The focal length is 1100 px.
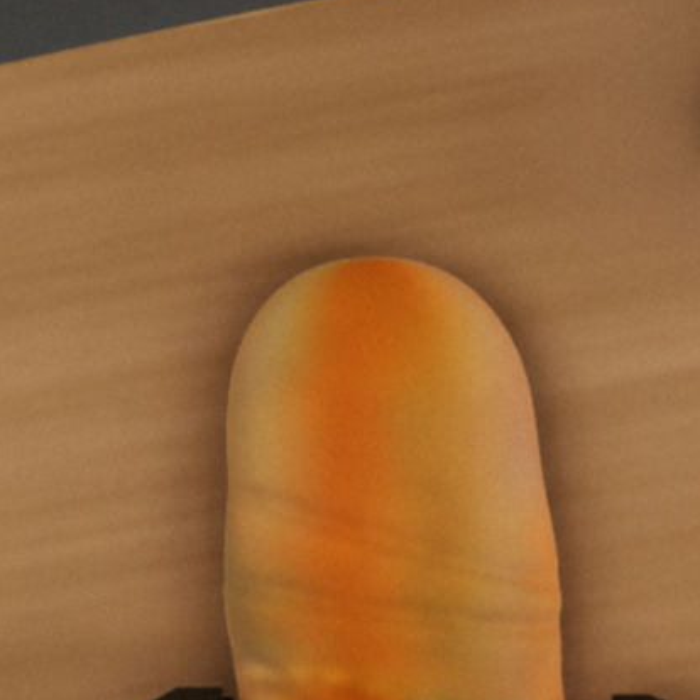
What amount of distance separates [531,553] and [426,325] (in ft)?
0.091

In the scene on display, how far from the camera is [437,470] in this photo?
0.117 m

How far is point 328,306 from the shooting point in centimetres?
11.8

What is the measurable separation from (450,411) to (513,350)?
0.037ft

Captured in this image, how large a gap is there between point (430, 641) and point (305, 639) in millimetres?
13

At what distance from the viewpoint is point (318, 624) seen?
116mm

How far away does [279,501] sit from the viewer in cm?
11.8

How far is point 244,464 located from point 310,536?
11 millimetres

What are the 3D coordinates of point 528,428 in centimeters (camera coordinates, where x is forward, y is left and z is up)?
(12.2, -2.0, -0.9)

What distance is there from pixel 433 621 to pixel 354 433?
2.2 centimetres

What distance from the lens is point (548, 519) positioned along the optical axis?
0.405ft

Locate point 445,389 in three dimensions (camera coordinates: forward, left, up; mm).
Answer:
(117, -10, -4)

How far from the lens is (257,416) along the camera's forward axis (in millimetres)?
119

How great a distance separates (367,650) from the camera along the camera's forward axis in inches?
4.59

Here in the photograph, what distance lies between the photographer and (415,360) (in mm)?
117

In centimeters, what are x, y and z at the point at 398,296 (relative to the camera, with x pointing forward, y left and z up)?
(11.8, -0.5, 0.6)

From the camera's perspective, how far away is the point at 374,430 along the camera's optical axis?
116 mm

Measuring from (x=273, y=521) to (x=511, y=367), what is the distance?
0.031 meters
